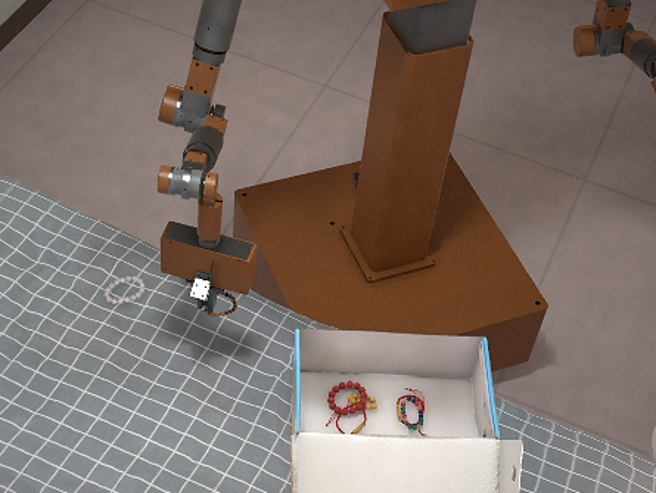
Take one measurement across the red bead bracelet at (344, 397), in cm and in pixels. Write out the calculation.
Real span ~ 6.9 cm
Edge pixels: (329, 397), (367, 397)
Span in the image = 367 - 329 = 38 px
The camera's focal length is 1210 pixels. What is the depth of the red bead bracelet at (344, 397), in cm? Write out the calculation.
Depth = focal length * real span / span in the image = 1210 * 6.9 / 38 = 219.7 cm
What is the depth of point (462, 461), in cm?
200.8
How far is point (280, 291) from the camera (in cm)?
269.5
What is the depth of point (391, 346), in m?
2.20
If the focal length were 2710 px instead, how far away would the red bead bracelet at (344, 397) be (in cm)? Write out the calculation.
Depth = focal length * real span / span in the image = 2710 * 6.9 / 38 = 492.1 cm
